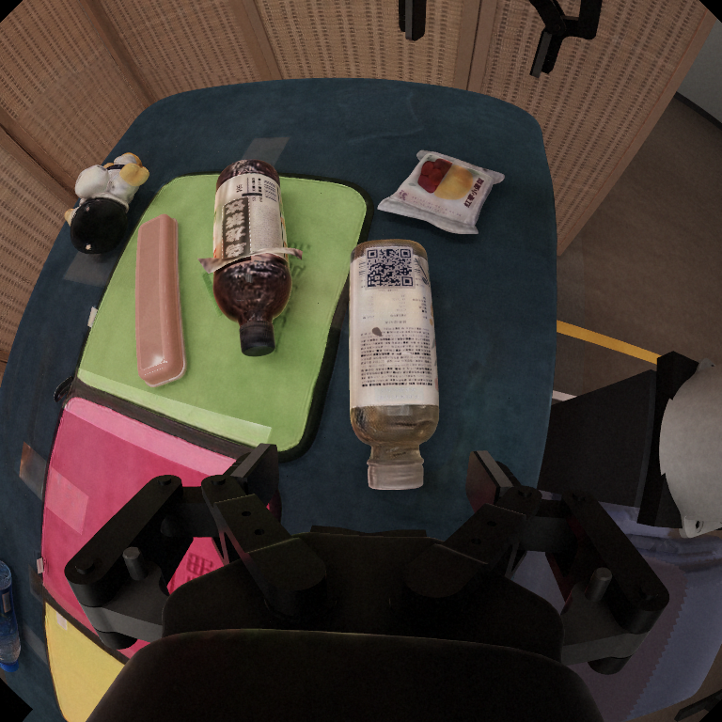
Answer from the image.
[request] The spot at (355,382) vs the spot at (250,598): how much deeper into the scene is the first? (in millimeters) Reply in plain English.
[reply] About 169 millimetres further away.
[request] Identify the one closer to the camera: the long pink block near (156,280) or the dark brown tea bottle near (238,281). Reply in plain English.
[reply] The dark brown tea bottle is the nearer one.
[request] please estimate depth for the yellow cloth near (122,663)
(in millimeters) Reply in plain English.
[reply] Roughly 205 millimetres from the viewpoint.
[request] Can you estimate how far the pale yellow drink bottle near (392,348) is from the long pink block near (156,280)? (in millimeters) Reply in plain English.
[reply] 241 millimetres or so.
